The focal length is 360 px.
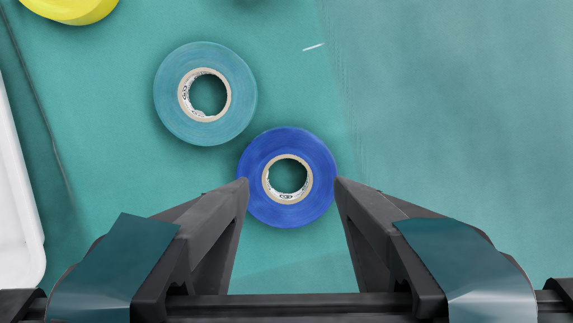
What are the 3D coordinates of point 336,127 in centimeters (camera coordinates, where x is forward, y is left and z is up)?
(27.5, -3.9, 2.6)

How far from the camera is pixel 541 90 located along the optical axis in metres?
0.289

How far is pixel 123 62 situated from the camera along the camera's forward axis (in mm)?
267

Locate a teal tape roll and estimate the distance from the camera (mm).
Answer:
(167, 80), 250 mm

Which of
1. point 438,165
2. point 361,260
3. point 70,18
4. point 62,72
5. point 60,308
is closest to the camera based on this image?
point 60,308

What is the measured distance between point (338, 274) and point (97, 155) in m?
0.216

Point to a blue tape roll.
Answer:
(312, 146)

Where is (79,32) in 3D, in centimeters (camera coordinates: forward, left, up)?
(26.3, 15.2, 9.5)

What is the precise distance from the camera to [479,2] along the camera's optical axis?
27.7 centimetres

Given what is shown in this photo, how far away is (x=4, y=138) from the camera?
247 mm

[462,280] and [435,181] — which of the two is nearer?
[462,280]

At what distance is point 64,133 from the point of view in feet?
0.904

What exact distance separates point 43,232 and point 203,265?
24.3 centimetres

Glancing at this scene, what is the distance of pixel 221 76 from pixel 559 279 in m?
0.216

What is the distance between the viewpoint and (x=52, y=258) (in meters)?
0.306

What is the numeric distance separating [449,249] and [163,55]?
0.800ft

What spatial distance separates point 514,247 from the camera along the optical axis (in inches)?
12.31

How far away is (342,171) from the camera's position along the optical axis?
281 millimetres

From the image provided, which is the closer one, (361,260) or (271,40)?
(361,260)
